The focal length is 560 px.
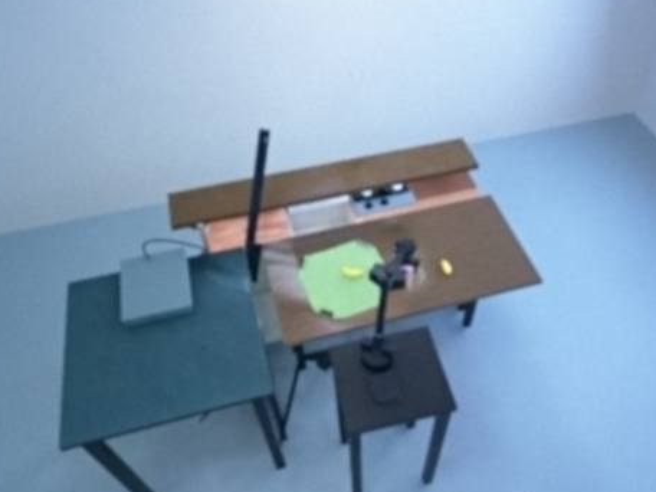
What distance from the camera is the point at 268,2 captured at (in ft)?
8.591

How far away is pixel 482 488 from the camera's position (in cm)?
218.4

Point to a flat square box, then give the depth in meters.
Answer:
[160,281], 1.976 meters

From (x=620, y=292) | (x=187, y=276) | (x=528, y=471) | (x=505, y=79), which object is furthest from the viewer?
(x=505, y=79)

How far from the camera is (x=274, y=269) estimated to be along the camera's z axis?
6.687 ft

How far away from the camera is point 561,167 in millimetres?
3381

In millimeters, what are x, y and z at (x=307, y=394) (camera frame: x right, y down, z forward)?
(-90, 668, 2502)

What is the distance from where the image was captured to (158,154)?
3099 mm

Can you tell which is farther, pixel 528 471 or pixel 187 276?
pixel 528 471

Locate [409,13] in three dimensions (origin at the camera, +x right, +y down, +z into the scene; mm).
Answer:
(412, -1166, 2810)

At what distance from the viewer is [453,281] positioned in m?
1.958

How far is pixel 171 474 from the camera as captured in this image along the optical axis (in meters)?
2.315

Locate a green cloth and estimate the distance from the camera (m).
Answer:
[341,301], 1.927 m

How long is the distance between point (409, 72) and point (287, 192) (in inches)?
51.37

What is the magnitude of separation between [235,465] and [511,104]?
8.469 ft

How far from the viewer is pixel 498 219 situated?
2139 millimetres

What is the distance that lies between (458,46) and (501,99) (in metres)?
0.527

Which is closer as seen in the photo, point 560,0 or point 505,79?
point 560,0

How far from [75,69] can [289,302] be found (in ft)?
5.218
